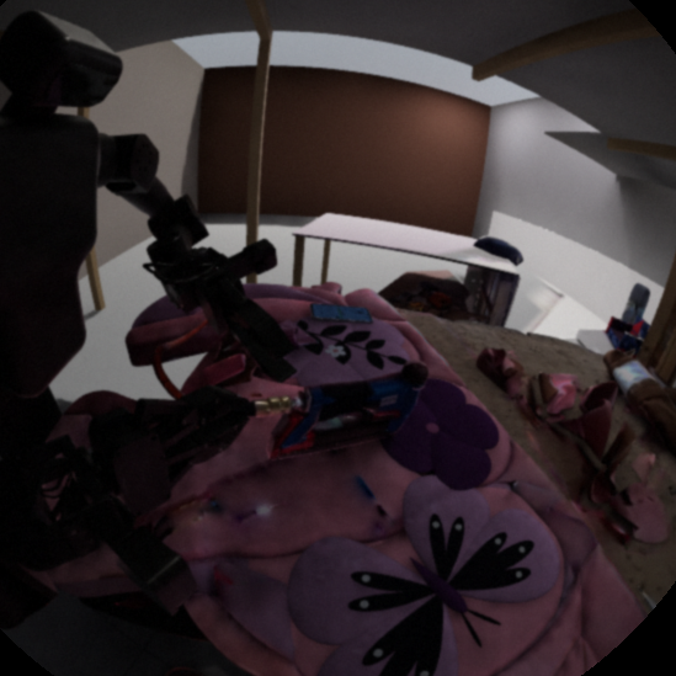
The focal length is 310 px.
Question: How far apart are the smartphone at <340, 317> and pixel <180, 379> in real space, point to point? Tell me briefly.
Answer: Somewhere around 170.4 cm.

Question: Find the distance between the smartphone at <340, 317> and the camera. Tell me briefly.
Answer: Depth: 79.0 cm.

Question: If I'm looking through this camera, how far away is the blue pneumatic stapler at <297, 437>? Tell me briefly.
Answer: Roughly 37.5 cm.

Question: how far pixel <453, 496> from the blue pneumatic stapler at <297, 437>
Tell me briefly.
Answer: Looks like 24.9 cm.

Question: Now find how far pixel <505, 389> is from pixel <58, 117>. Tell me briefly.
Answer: approx 105.3 cm

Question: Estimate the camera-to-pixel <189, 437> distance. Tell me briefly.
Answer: Its depth is about 28.0 cm.

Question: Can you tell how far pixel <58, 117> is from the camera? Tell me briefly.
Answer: About 17.6 cm from the camera.

